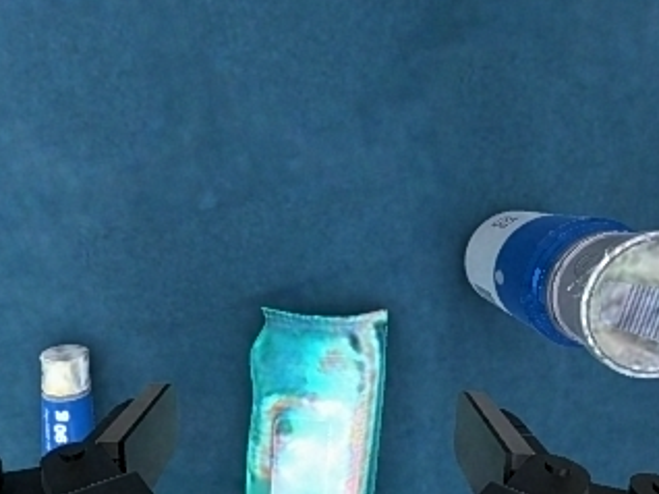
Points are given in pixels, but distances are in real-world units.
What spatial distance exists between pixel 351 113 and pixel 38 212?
0.23m

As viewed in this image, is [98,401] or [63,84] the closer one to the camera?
[63,84]

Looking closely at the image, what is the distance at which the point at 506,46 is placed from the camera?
0.32 m

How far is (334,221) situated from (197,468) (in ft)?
0.71

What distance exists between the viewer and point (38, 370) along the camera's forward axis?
0.34 metres

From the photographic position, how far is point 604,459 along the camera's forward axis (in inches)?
14.00

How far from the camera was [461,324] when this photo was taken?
342mm

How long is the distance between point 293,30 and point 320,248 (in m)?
0.14

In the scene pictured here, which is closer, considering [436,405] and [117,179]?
[117,179]

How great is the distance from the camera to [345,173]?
0.33 m

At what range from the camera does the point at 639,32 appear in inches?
12.76

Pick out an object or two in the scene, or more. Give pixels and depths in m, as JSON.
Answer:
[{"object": "small round container", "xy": [570, 283], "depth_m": 0.204}, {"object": "green wet wipes pack", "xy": [345, 372], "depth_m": 0.305}]

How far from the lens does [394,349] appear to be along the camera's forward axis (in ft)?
1.13

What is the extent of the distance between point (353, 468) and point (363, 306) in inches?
4.41

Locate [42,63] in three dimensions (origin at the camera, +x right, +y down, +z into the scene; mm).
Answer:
(-192, -119, 318)

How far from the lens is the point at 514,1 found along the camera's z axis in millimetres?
321

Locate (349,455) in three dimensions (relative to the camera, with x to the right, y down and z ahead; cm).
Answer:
(1.2, 14.5, 31.1)
